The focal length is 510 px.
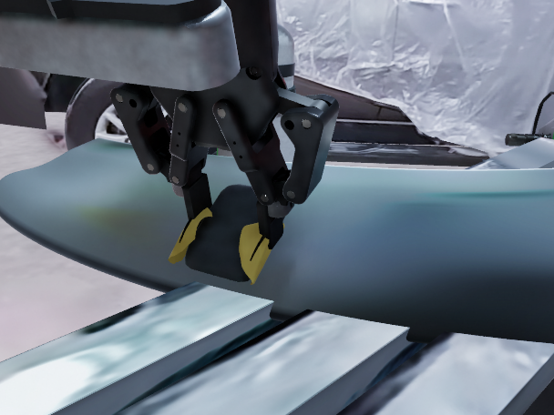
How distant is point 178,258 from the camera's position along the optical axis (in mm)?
346

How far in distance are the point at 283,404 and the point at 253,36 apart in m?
0.18

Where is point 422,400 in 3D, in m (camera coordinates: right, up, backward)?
(0.070, -0.094, -0.249)

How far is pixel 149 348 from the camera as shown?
281mm

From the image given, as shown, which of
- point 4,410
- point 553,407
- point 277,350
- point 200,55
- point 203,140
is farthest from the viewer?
point 553,407

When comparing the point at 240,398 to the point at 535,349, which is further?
the point at 535,349

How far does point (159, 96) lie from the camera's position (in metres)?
0.30

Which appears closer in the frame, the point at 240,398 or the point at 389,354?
the point at 240,398

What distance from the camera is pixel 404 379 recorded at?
0.26 metres

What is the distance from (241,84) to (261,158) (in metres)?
0.05

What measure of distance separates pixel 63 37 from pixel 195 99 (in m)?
0.10

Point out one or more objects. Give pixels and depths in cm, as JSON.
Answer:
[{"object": "dark sanding block", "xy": [235, 232], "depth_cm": 33.7}]

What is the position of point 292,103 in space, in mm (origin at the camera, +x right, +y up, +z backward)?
(8, 55, -273)

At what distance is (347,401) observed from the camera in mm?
279

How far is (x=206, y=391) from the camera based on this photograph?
25.3 centimetres

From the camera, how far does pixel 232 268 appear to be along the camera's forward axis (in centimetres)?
32.7

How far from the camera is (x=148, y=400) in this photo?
0.25 meters

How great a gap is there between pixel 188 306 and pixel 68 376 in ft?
0.26
